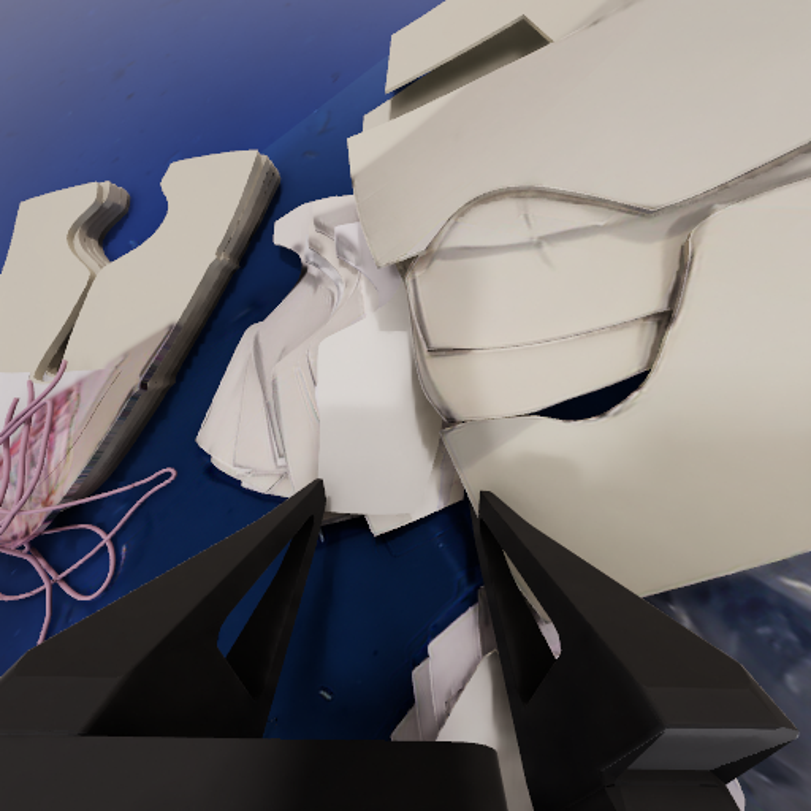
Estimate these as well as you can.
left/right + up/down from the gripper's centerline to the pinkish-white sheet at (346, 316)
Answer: 3.2 centimetres to the left / 6.7 centimetres up
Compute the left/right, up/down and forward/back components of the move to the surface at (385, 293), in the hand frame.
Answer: 0.9 centimetres to the left / 7.8 centimetres up / 8.1 centimetres forward
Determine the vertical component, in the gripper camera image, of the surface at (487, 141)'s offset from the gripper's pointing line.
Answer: 14.5 centimetres up
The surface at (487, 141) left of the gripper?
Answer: no
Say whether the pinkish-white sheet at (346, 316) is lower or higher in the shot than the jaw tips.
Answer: higher
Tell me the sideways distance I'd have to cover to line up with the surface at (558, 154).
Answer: 7.0 centimetres to the right
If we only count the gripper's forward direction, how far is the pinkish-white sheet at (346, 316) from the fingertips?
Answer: around 7.2 centimetres
